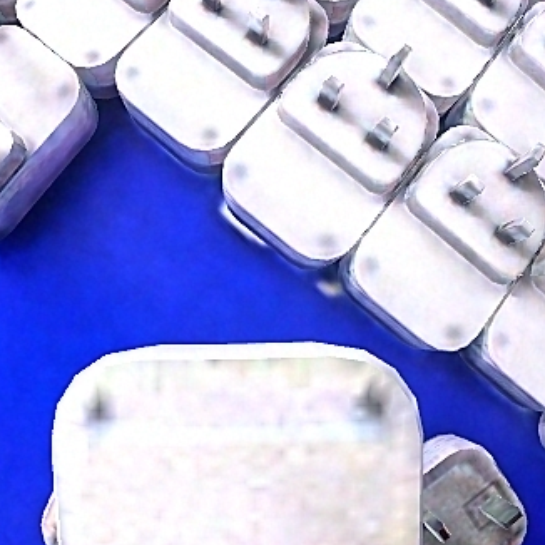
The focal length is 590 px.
Operator: Can you measure the white electrical adapter at 30,122 to point 361,231?
Robot: roughly 12.9 cm
Operator: Point 126,445: less than 5 cm from camera? (Y/N)
Robot: N
Operator: Between point 69,336 and point 494,199, which is nearer the lens?
Robot: point 494,199
Operator: What's the camera's distance to the white electrical adapter at 30,122?
Robot: roughly 20.4 cm
Operator: Compute the depth of point 4,231 in camera coordinates.
Robot: roughly 22.6 cm
Operator: what is distance of point 472,246 to the camera
Robot: roughly 19.9 cm
Operator: Let me know the depth of point 361,231.
Robot: roughly 20.8 cm
